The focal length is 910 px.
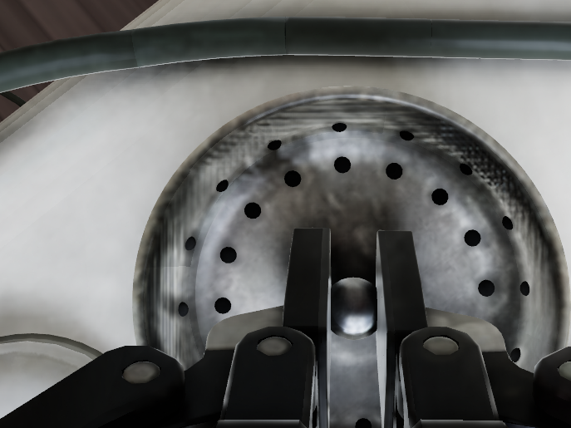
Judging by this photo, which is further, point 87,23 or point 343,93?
point 87,23

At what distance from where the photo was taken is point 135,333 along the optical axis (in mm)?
167

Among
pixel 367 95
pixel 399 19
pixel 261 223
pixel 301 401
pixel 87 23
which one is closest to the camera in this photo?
pixel 301 401

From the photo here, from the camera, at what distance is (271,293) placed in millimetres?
185

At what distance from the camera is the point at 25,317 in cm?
21.7

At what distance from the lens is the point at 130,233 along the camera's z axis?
220mm

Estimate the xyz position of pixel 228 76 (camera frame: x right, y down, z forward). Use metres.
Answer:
(-0.014, -0.034, 0.226)

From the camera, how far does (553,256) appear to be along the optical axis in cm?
16.1

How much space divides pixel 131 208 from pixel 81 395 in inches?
4.02

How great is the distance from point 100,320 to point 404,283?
0.300 ft

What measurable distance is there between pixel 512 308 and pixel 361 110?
50 millimetres

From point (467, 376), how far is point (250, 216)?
0.235ft

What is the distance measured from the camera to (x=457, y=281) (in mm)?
181

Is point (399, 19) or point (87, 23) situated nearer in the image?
point (399, 19)

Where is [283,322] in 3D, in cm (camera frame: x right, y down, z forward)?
(0.0, 1.7, 14.1)

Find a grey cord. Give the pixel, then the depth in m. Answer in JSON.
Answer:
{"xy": [91, 55], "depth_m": 0.219}

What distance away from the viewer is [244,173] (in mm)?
181

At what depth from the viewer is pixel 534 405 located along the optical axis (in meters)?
0.126
